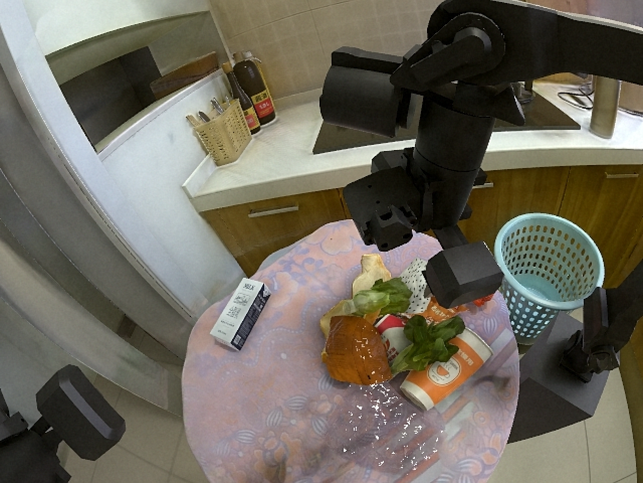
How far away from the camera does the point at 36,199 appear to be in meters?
0.480

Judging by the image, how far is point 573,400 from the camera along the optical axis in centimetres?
27.6

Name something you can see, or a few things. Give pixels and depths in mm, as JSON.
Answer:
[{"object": "light blue basket", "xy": [543, 304], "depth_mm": 443}, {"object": "clear plastic wrapper", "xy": [368, 411], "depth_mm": 368}, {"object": "dark green leafy vegetable", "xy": [426, 344], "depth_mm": 371}, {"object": "orange paper cup", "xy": [437, 385], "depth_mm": 332}, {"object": "beige utensil basket", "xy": [222, 128], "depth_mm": 780}]

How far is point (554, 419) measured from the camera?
0.332m

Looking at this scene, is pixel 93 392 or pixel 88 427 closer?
pixel 88 427

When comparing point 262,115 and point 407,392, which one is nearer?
point 407,392

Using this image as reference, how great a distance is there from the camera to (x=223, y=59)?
987 mm

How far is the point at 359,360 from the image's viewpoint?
39.0cm

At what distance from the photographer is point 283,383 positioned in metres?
0.444

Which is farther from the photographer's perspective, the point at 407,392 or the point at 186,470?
the point at 186,470

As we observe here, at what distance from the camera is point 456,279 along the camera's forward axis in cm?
20.0

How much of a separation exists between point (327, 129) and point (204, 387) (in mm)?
720

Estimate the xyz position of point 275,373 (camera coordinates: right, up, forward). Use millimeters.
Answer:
(-78, -226, 461)

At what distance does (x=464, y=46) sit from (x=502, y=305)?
450 millimetres

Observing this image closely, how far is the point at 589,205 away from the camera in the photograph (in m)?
0.593

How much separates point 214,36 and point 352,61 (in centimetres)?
109.8

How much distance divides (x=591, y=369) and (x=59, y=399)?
0.598 metres

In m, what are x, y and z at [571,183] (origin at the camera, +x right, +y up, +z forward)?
(0.664, 0.154, 0.566)
